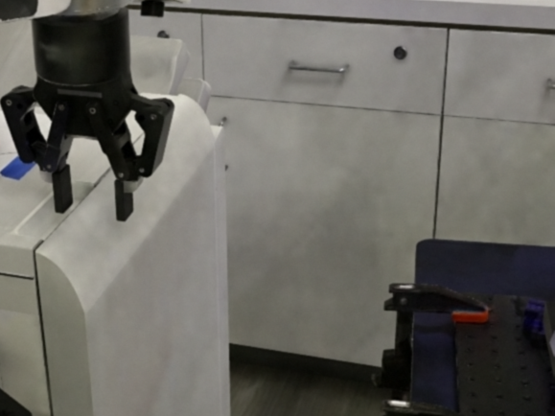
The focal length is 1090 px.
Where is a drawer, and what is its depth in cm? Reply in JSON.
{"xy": [324, 66], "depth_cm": 197.3}
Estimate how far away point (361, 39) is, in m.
1.928
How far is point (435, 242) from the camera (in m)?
1.327
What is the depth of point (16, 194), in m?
0.929
